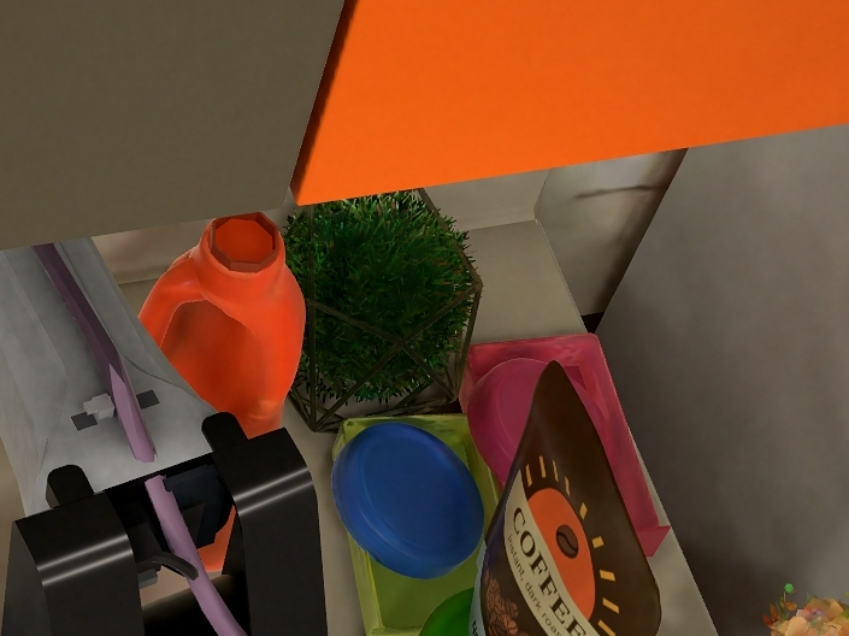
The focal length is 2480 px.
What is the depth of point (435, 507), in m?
1.265
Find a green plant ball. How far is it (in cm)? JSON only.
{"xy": [372, 252], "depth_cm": 126.4}
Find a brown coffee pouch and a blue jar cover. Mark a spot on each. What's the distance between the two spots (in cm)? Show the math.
Brown coffee pouch: pixel (583, 563), depth ~ 105.5 cm
Blue jar cover: pixel (441, 511), depth ~ 126.6 cm
Offset in the image plane ~ 4.5 cm
Depth offset = 126.6 - 105.5 = 21.1 cm
Total distance = sqrt(offset in the image plane**2 + depth offset**2) = sqrt(4.5**2 + 21.1**2) = 21.6 cm
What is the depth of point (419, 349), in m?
1.277
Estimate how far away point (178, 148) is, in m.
0.556
